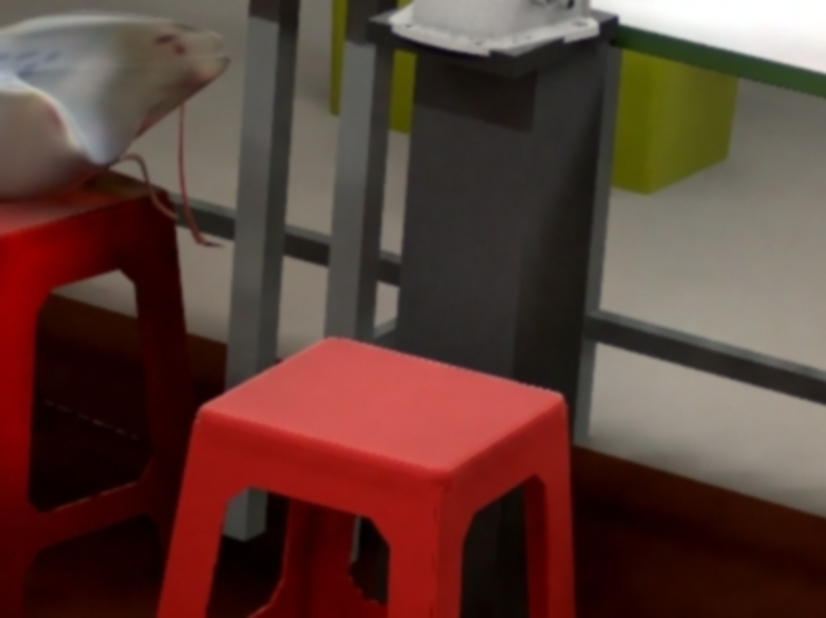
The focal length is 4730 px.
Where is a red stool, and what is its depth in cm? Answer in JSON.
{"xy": [472, 438], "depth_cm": 444.6}
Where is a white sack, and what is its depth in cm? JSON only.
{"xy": [121, 68], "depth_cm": 494.4}
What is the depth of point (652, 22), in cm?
480.7
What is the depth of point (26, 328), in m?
4.91
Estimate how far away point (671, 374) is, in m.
5.99
